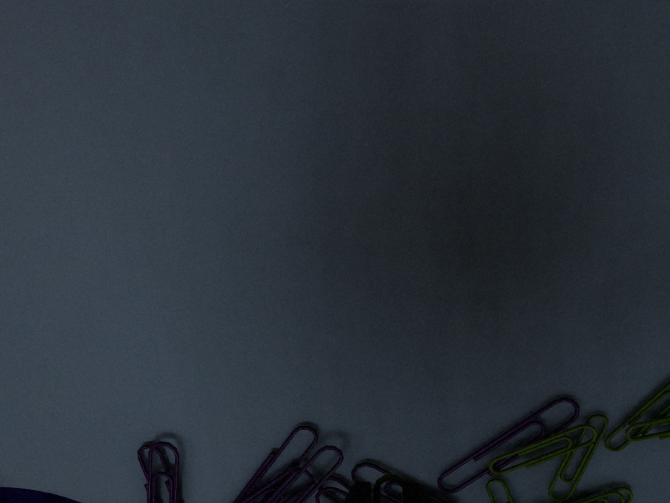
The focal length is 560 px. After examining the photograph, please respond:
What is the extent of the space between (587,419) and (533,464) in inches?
0.81

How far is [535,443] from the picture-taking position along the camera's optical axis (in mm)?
163

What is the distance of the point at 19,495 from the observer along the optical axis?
18.4 cm

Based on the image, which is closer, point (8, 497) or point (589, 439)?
point (589, 439)

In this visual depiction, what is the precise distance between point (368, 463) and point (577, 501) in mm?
65

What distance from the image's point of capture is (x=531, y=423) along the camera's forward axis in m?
0.163

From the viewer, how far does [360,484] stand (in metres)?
0.101

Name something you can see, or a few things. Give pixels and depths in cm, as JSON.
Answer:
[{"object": "purple clip", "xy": [150, 496], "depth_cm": 17.7}]

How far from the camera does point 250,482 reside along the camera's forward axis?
0.574 feet

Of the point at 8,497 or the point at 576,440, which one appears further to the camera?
the point at 8,497

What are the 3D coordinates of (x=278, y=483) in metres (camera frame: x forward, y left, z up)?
(0.174, 0.018, -0.072)

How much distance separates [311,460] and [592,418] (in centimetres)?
8.3

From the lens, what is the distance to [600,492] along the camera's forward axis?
0.171 metres

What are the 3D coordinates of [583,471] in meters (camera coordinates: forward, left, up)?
(0.167, -0.074, -0.066)

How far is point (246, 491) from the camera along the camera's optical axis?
17.7 centimetres

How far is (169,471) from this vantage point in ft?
0.579
